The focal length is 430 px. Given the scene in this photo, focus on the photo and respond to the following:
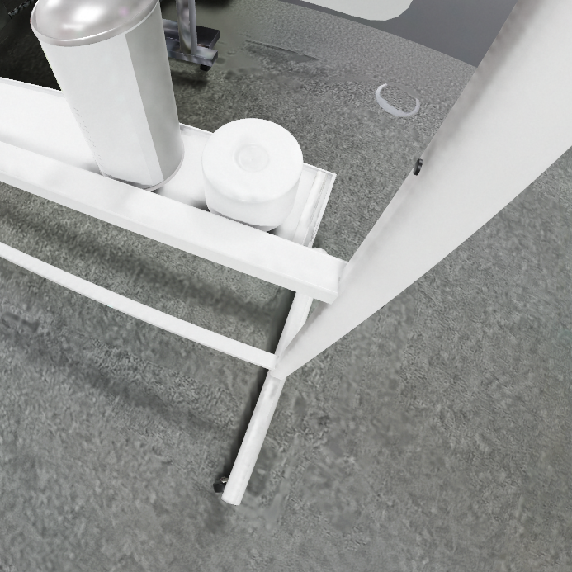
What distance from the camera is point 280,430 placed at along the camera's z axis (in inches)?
34.70

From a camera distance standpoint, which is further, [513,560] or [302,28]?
[302,28]

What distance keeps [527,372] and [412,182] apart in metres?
1.035

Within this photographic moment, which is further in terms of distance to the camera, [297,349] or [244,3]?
[244,3]

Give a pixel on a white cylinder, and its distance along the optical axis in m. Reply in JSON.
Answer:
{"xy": [265, 171], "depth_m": 0.252}

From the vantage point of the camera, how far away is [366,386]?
0.925 meters

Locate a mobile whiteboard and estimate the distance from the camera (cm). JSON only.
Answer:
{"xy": [541, 92], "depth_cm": 7.7}

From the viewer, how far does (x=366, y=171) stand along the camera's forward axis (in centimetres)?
107.8

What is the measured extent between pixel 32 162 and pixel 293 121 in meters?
0.933

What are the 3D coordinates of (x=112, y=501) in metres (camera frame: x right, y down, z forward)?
(-0.364, 0.470, 0.798)

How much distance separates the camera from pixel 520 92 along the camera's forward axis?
0.262ft

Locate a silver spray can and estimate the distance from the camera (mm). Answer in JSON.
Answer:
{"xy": [109, 82], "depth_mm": 183}

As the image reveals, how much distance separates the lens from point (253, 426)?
77.9 centimetres

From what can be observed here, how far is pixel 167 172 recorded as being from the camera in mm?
286

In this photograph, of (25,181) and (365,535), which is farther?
(365,535)

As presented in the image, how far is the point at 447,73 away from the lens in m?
1.225

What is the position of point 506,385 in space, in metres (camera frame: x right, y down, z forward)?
(0.544, 0.249, 0.954)

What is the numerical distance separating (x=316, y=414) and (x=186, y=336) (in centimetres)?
35.6

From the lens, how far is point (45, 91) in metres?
0.307
